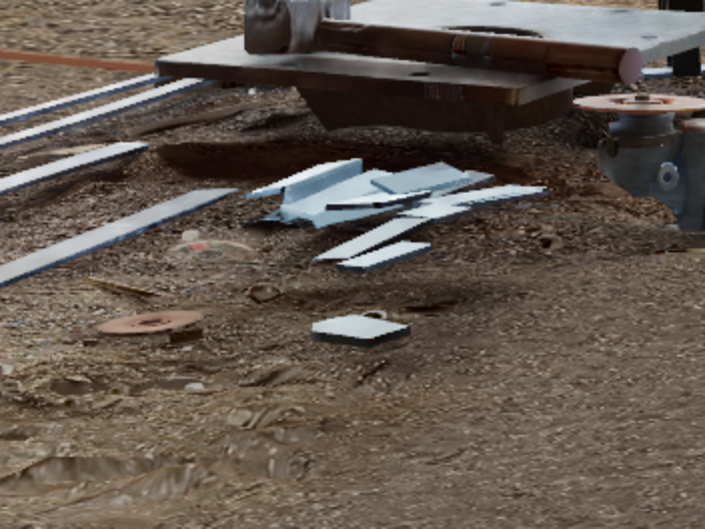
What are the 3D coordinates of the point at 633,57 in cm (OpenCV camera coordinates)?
(19.6, -14.5, 406.2)

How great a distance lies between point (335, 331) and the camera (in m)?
3.47

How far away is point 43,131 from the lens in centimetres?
424.4

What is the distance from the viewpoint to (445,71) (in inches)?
162.09

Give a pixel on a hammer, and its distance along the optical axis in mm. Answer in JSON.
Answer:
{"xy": [271, 15], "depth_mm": 4124}

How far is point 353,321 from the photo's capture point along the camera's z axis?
11.441 ft

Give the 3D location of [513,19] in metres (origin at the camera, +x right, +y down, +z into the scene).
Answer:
(0.121, -0.184, 4.359)

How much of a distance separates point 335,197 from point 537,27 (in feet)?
1.38

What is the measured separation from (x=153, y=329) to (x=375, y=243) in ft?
0.93

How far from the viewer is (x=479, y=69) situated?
411.7 centimetres

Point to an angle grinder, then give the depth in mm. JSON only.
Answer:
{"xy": [697, 175], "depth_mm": 3838}

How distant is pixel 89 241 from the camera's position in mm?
3857

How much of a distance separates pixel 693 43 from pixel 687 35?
0.01 metres

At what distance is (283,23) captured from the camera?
4.12 meters

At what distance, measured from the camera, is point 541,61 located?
407.7cm

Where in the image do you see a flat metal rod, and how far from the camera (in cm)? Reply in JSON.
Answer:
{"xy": [95, 157], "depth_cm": 417.8}
